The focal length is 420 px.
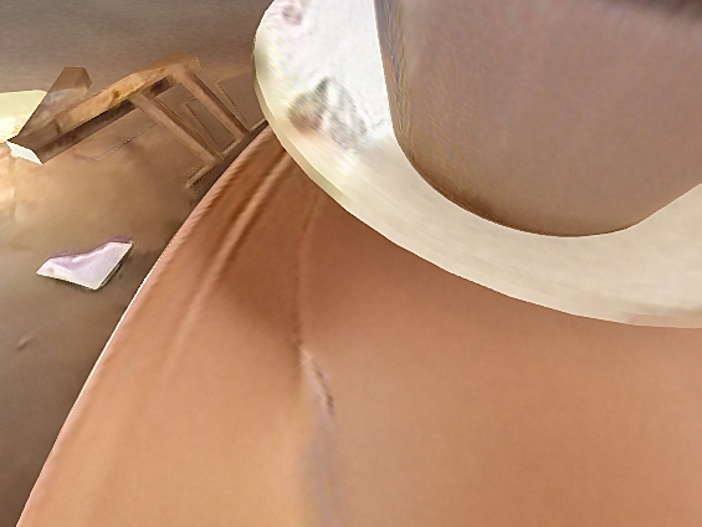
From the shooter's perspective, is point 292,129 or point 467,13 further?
point 292,129

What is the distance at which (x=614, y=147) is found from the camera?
6.8 centimetres

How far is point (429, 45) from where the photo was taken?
7.6 centimetres

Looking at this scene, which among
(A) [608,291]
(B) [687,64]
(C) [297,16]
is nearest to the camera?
(B) [687,64]

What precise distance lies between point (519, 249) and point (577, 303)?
3.9 centimetres

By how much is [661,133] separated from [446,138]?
0.142ft

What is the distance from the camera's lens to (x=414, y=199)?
0.353 ft

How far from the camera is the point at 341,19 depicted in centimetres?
14.1

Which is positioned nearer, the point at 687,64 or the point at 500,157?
the point at 687,64

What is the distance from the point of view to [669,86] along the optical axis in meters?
0.055

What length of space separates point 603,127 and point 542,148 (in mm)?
12

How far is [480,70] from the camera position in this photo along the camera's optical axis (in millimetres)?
70

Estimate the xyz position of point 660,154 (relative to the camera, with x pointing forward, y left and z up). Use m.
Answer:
(0.068, -0.059, 0.021)

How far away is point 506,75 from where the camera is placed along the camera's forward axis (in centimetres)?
6.7

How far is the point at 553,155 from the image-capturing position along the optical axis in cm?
7.6

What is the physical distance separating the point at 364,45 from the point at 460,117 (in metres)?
0.080

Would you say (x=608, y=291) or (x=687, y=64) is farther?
(x=608, y=291)

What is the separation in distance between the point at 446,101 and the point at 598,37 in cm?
3.3

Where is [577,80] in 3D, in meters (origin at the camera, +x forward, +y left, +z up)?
(0.060, -0.037, 0.030)

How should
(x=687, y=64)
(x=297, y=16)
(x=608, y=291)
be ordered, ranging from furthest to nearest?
(x=297, y=16), (x=608, y=291), (x=687, y=64)

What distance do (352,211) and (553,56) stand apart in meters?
0.042

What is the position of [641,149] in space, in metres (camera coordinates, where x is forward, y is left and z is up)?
(0.067, -0.054, 0.021)

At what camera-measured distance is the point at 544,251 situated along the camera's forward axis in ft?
0.334
